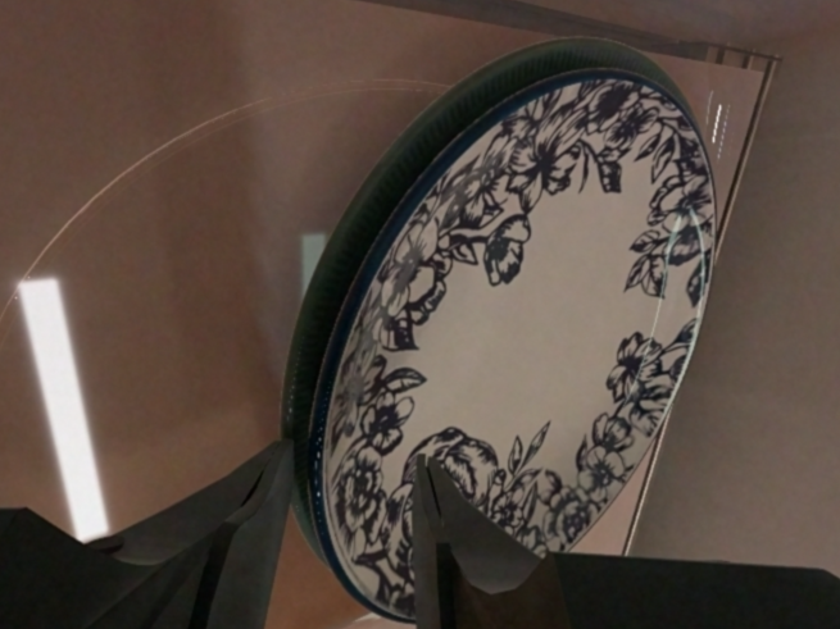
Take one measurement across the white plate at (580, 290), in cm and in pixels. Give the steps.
Physical size ≈ 20.1 cm
Opposite edges: (377, 614), (646, 76)
Size in the image = sqrt((646 - 377)^2 + (614 - 76)^2) = 602 px
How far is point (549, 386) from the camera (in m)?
0.23
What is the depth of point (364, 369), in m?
0.15
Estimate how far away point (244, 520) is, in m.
0.09
